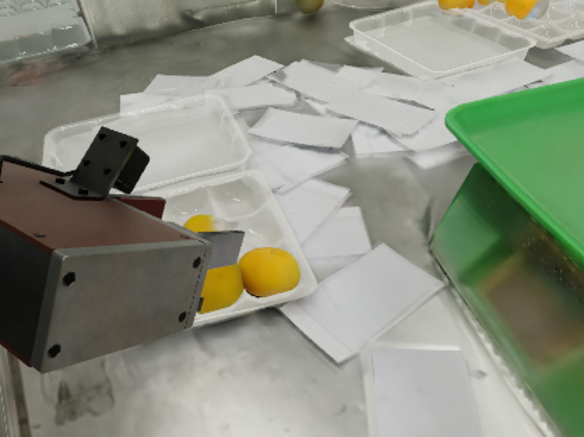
Query: distance camera the white paper located at (356, 74)
Answer in a sentence.
Result: Its depth is about 666mm.
Query: Any idea how wide the persimmon located at (280, 267) is? Tell me briefly.
Result: Somewhere near 45mm.
Query: Need the farther of the open container located at (439, 42) and the persimmon located at (280, 267) from the camera. Tell me briefly.
Result: Probably the open container.
Query: Depth to the upturned container located at (4, 35), please. Tell me briefly.
Result: Looks like 778mm.
